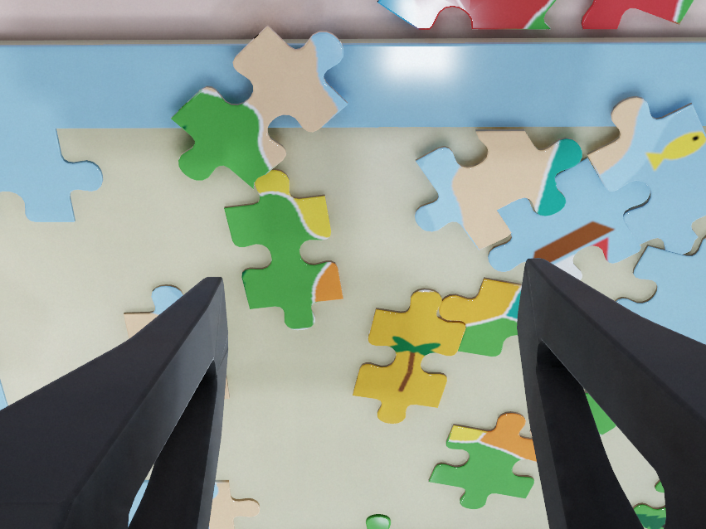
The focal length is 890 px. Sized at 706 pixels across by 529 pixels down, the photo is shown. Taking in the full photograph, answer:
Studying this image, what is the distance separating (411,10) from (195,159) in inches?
2.00

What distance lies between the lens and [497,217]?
0.608ft

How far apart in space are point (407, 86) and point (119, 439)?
0.338 ft

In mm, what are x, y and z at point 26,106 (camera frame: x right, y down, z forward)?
(-63, -31, 171)

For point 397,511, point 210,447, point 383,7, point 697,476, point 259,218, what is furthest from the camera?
point 397,511

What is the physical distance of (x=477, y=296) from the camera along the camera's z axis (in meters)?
0.198

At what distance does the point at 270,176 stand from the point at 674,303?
9.4 cm

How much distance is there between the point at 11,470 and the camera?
7.7 cm

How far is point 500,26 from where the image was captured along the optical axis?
165 mm

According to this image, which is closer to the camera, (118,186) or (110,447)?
(110,447)

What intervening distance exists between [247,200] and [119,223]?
2.8 centimetres

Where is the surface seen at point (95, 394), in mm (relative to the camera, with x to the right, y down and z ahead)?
(-27, 14, 94)

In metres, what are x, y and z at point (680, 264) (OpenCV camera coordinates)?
(0.071, 0.000, 0.193)

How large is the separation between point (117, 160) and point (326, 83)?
46mm

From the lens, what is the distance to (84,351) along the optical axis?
0.208m

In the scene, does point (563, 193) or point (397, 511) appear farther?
point (397, 511)

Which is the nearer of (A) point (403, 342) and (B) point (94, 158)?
(B) point (94, 158)

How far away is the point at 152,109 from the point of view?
17.1cm

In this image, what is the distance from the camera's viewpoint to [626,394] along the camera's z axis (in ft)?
0.325

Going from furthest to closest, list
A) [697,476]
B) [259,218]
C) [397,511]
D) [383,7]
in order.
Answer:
[397,511], [259,218], [383,7], [697,476]

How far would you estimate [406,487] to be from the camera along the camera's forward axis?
23.5 centimetres

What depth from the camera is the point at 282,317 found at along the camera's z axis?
0.202m
